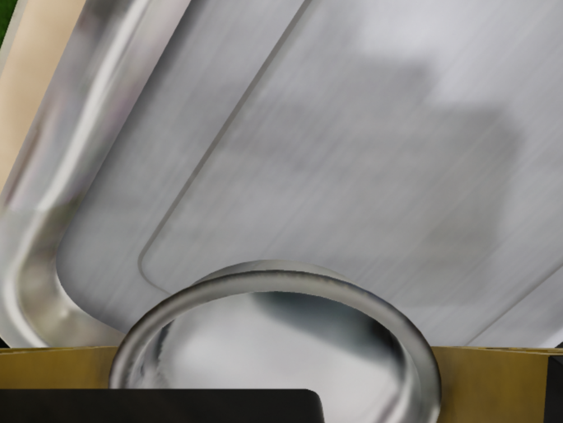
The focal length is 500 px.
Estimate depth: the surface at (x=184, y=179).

approx. 14.8 centimetres

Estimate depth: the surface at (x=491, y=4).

approx. 12.0 centimetres

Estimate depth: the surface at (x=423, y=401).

approx. 12.5 centimetres

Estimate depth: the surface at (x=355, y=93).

approx. 13.2 centimetres

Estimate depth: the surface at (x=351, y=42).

approx. 12.6 centimetres

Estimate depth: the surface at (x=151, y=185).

approx. 15.0 centimetres

